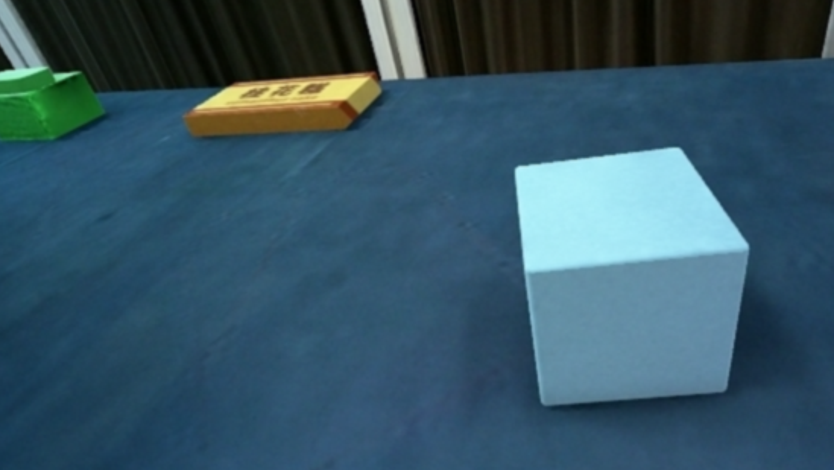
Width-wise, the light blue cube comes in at 1.9 inches.
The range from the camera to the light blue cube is 4.9 inches.
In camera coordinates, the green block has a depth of 16.1 inches.
